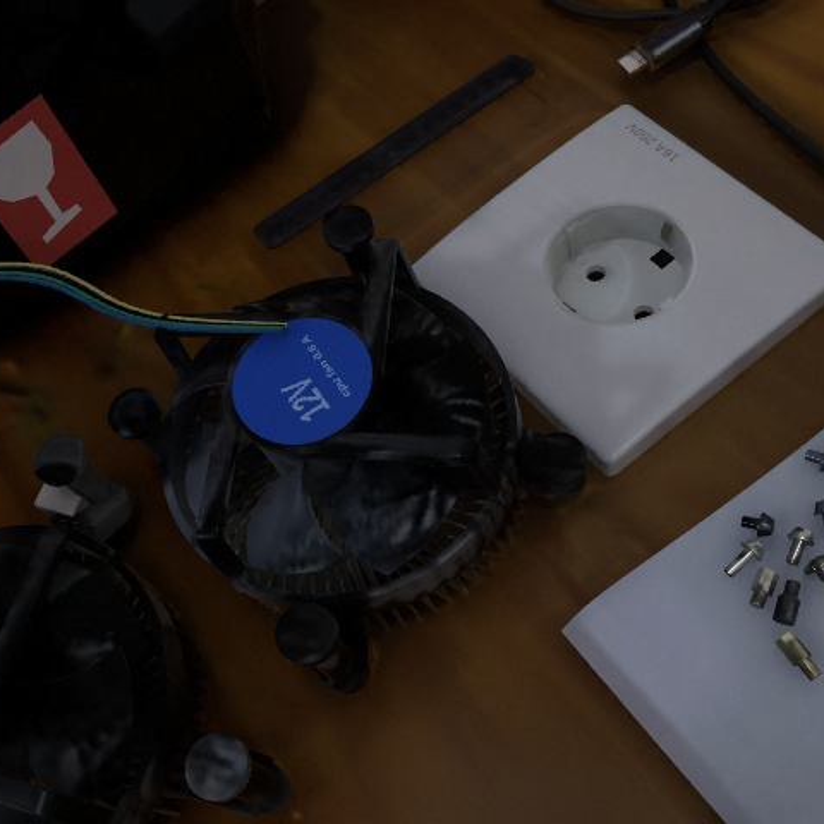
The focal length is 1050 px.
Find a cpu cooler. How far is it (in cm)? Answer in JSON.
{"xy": [71, 702], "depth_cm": 23.5}
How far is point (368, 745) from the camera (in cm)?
25.6
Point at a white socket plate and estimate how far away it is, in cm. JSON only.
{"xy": [642, 325], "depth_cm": 27.5}
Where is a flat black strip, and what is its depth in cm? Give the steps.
Location: (472, 90)
Edge pixels: (260, 240), (526, 60)
Size in pixels = √((526 - 260)² + (240 - 60)²) = 321 px
Actual size ≈ 10.4 cm
Distance = focal length · actual size / size in pixels = 1050 · 10.4 / 321 = 34.0 cm
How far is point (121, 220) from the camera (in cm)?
32.7
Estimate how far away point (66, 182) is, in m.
0.302
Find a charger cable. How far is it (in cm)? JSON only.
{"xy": [687, 19], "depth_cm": 31.3}
